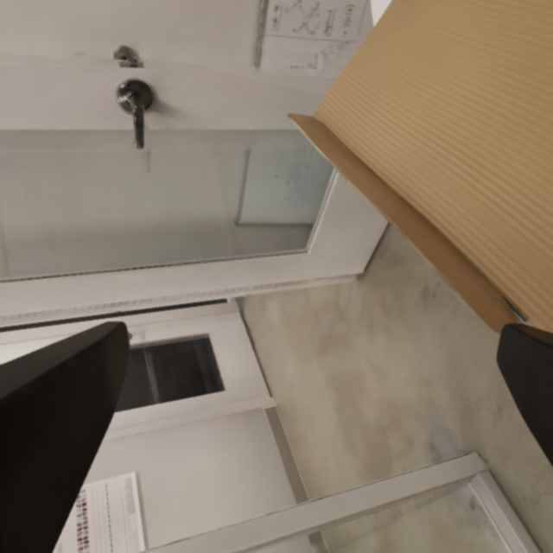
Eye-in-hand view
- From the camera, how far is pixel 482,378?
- About 1.533 m from the camera.
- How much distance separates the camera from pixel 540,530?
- Its depth is about 1.382 m.
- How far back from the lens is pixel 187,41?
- It's roughly 1.355 m from the lens.
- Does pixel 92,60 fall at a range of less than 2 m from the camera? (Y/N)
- Y
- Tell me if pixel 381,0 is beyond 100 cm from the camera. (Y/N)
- N
